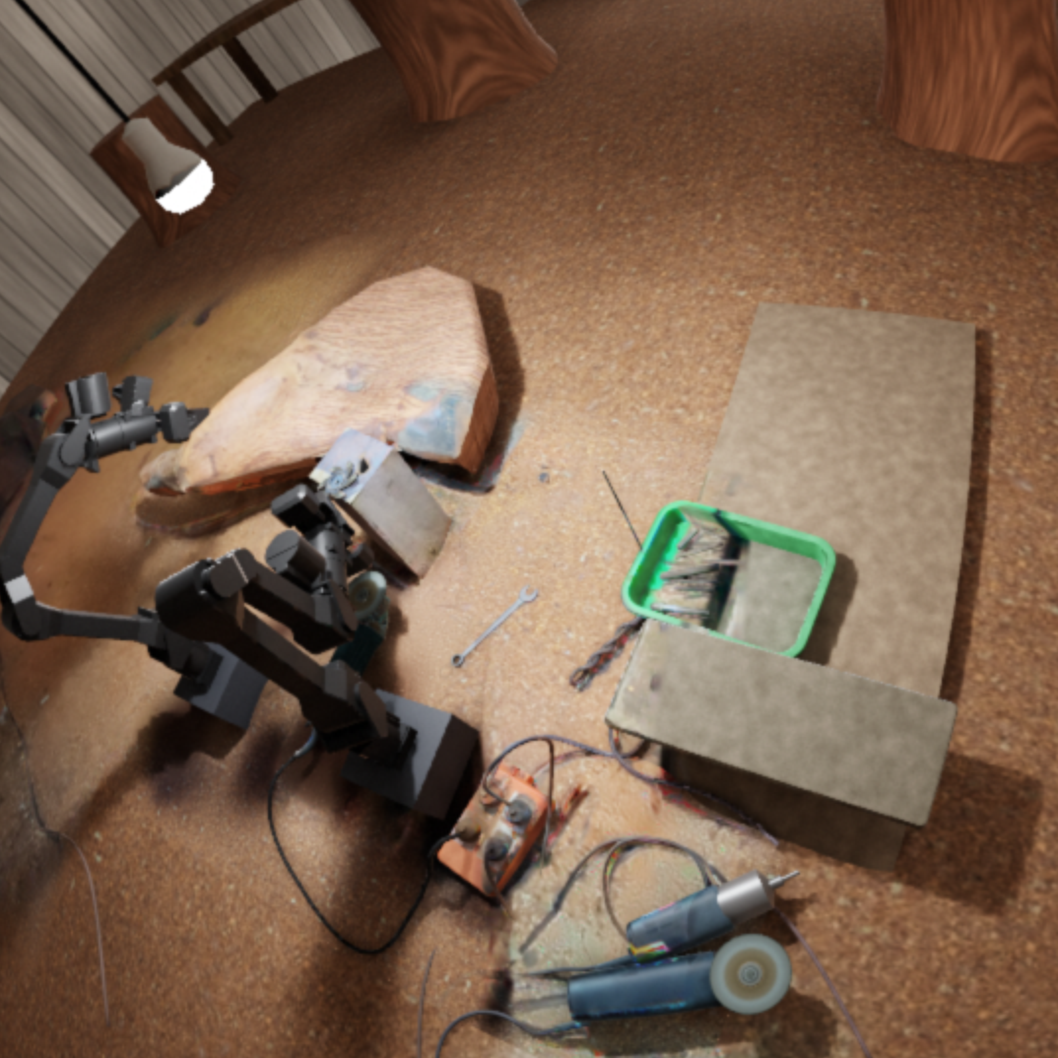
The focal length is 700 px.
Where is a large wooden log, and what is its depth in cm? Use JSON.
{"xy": [422, 389], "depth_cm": 114.4}
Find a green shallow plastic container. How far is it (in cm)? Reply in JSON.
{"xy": [759, 584], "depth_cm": 91.9}
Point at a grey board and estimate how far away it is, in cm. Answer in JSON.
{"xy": [708, 718], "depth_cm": 78.7}
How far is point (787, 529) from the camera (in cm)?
90.0
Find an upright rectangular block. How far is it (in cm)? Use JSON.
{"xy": [383, 509], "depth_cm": 106.8}
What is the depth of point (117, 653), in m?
1.476
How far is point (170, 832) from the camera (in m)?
1.200
